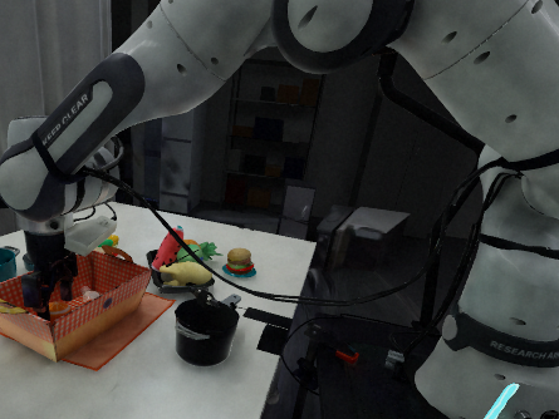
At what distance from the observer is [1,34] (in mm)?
1024

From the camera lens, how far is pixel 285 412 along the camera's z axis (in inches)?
59.20

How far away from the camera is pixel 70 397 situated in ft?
1.491

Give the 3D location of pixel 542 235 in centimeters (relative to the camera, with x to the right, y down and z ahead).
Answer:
(30.6, 4.0, 49.5)

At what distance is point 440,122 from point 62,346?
0.839 meters

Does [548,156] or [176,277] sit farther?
[176,277]

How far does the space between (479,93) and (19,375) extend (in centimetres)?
71.1

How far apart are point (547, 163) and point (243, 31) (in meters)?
0.329

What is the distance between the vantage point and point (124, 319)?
0.672 metres

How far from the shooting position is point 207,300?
0.480 meters

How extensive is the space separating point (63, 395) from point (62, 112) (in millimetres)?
406

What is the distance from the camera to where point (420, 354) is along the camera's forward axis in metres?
0.718

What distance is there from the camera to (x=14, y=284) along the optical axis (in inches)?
22.45

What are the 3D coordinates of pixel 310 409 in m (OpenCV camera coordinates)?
(0.131, 0.927, 1.554)

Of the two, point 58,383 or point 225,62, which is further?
point 58,383

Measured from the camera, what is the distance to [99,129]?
392 mm

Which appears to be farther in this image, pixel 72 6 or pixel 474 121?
pixel 72 6
